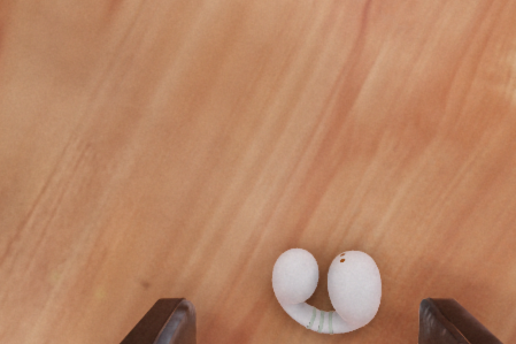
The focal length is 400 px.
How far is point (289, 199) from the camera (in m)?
0.11
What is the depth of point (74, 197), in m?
0.11
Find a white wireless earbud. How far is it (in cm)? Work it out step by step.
Location: (301, 281)
Edges: (273, 289), (381, 294)
Apparent size = √((381 − 273)² + (294 − 289)²) = 108 px
Physical size ≈ 2.6 cm
Distance from the camera = focal length × physical size ÷ apparent size = 400 × 2.6 ÷ 108 = 9.6 cm
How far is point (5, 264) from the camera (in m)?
0.11
